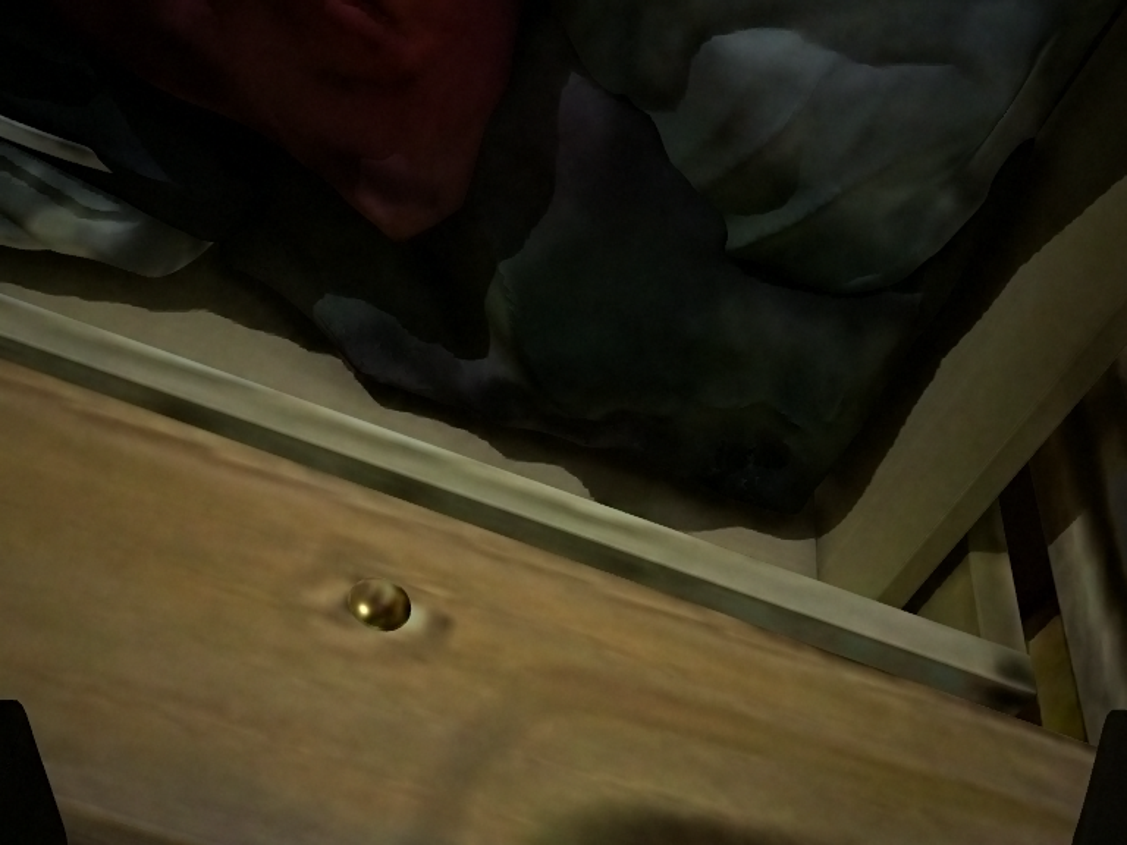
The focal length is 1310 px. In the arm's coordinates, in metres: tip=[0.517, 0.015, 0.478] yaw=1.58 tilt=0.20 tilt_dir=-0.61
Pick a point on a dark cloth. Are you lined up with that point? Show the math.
Dark cloth: pixel (649, 294)
Where the gripper would land: above the image
Error right in the image ≈ -0.006 m
Error up in the image ≈ -0.192 m
Image right, in the arm's axes = (cos(yaw), sin(yaw)) = (cos(1.58), sin(1.58)) = (-0.009, 1.000)
Image up, in the arm's axes = (-sin(yaw), cos(yaw)) = (-1.000, -0.009)
Move = error right × image right + error up × image up = -0.006 × (-0.009, 1.000) + (-0.192) × (-1.000, -0.009) = (0.192, -0.004) m
Goal = tip + move = (0.517, 0.015) + (0.192, -0.004) = (0.709, 0.011) m
Length of the move = √(0.192² + (-0.004)²) = 0.192 m
Lined up (within 0.02 m)? 0.192 ≥ 0.02, so no
